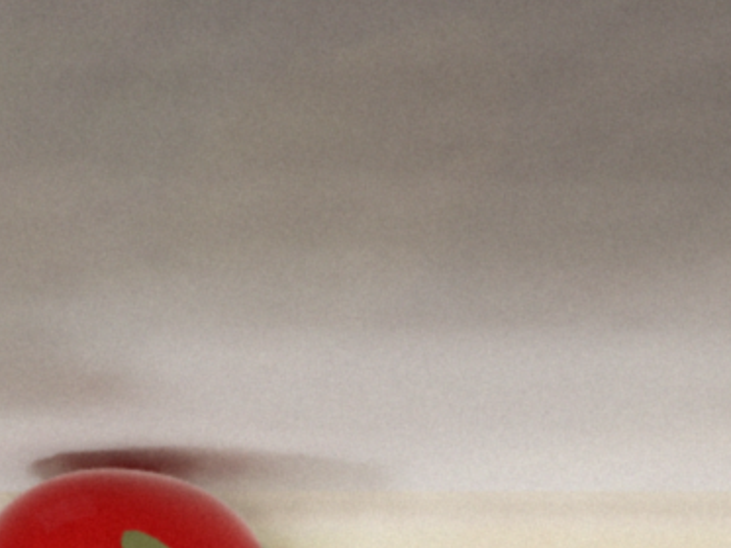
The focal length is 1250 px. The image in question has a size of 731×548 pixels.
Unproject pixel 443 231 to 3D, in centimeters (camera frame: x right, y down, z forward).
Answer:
(0.4, -0.2, 7.7)

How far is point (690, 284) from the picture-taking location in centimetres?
9.0

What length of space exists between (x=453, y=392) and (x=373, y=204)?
0.049 m

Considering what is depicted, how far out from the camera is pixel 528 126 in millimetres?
64

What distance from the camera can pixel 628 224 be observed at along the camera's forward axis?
0.256 feet

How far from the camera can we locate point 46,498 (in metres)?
0.135

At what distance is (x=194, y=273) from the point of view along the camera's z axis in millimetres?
81

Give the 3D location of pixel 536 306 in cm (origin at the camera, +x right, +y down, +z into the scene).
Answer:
(1.2, 0.2, 9.3)

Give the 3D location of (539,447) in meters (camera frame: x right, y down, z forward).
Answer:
(0.019, 0.020, 0.147)

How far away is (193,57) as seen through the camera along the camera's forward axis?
5.4cm

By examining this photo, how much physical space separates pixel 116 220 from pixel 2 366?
36 mm

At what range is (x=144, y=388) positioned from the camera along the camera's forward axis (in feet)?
0.366

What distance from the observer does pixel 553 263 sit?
8.4 cm

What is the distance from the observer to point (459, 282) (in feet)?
0.285
